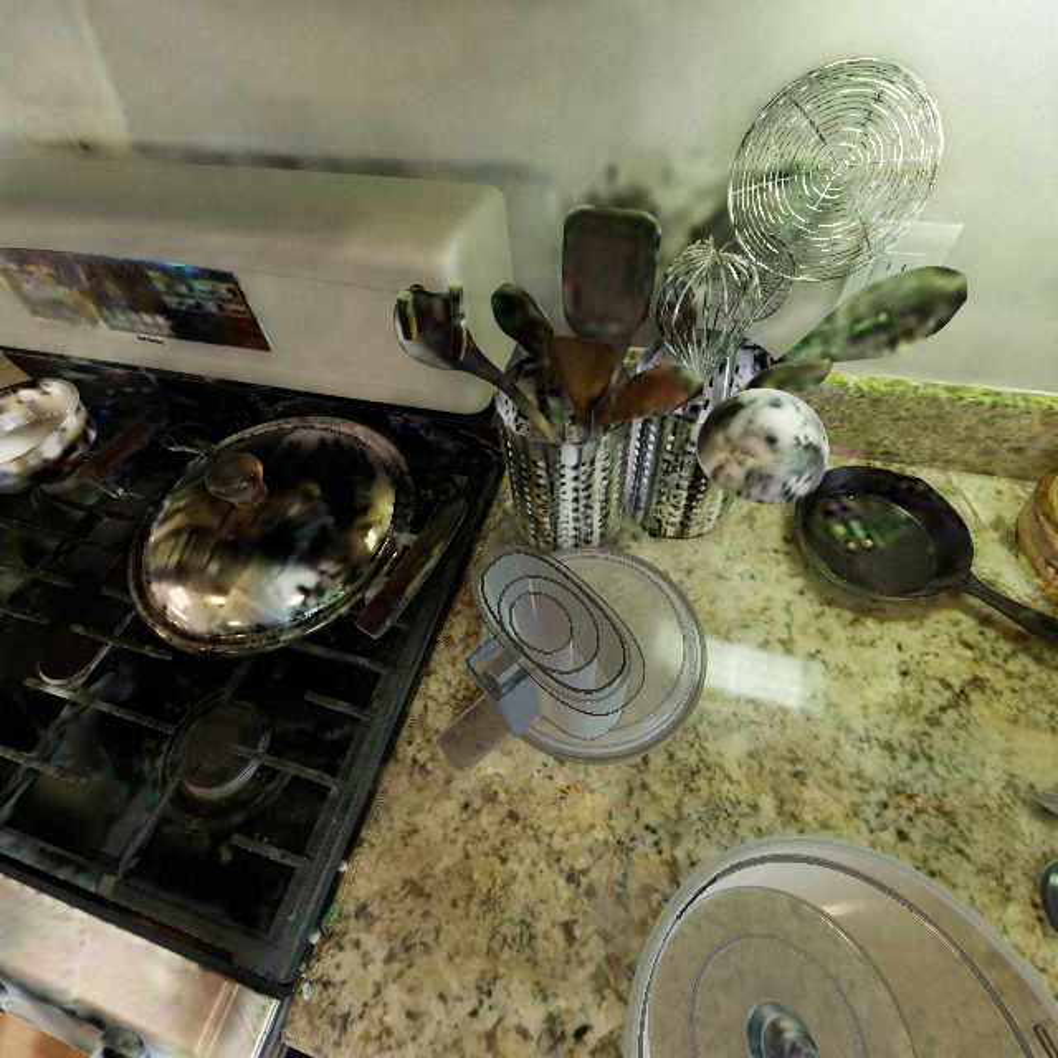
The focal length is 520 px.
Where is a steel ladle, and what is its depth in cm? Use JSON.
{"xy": [749, 437], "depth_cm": 32.9}
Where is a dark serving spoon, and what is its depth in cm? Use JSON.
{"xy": [523, 316], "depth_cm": 41.8}
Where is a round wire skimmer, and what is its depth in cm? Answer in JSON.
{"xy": [915, 78], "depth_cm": 34.8}
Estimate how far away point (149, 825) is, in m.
0.424
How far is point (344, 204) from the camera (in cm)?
44.3
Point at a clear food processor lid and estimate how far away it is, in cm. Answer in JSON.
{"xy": [595, 683], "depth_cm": 34.0}
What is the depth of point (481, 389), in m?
0.512
